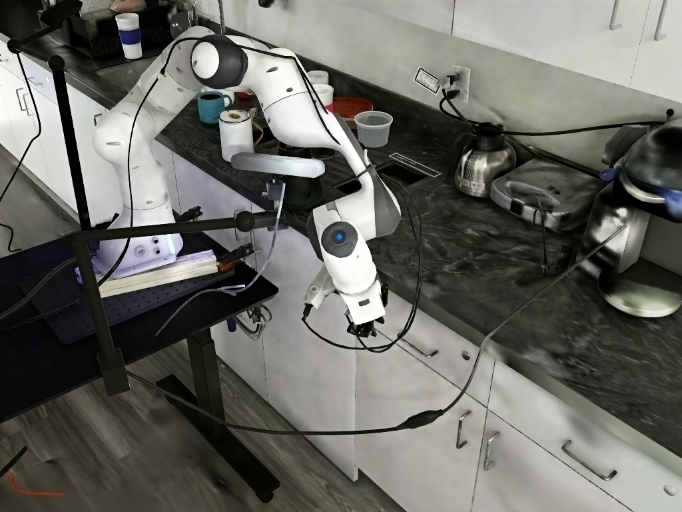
deeper object, the clear plastic tub at 372,134 vs the steel coffee carafe at 487,164 - the clear plastic tub
the white cup at 133,37 ↔ the spot at 587,48 distance - 6.6 feet
the spot at 587,48 z distance from camera - 4.3 feet
the spot at 617,309 camera depth - 4.8 feet
the clear plastic tub at 372,134 to the steel coffee carafe at 487,164 dist - 1.4 feet
camera-to-white cup at 133,37 distance - 9.1 feet
the spot at 122,249 range from camera - 5.5 feet
